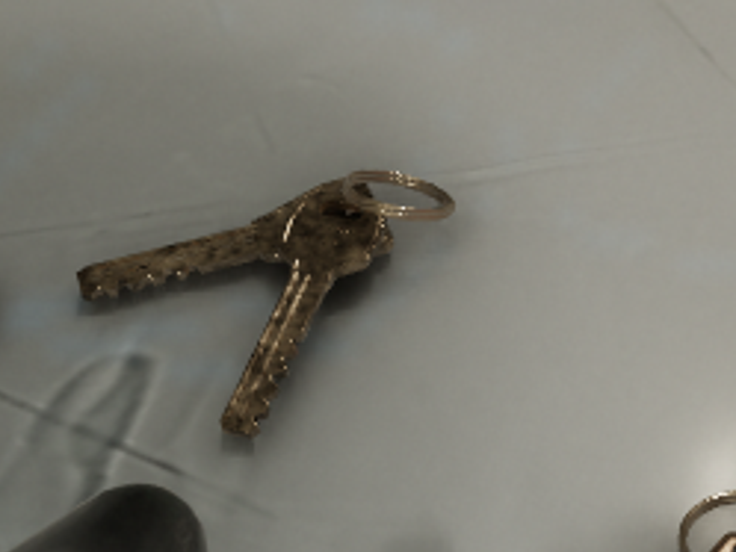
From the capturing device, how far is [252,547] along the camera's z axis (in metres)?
0.175

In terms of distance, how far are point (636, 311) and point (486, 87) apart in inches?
3.25

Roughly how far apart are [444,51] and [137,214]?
0.291 feet

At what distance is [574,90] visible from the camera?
0.260 meters

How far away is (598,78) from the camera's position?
0.263 m

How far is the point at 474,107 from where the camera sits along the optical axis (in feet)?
0.844

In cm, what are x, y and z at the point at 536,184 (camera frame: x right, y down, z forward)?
(3.8, -2.1, 23.5)

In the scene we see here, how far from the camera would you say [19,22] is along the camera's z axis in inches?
11.65

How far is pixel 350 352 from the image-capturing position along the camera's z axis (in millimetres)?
204

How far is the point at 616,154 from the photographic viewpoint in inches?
9.47

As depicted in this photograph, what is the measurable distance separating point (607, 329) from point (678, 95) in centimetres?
8.2

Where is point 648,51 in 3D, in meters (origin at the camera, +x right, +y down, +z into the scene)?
(0.073, -0.059, 0.270)

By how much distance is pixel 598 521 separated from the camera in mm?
171

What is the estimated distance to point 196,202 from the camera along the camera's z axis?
24.0cm

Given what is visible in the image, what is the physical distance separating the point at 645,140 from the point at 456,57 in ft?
0.184

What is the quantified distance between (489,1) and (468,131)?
5.8 centimetres

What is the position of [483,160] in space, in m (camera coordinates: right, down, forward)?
(0.027, -0.026, 0.243)
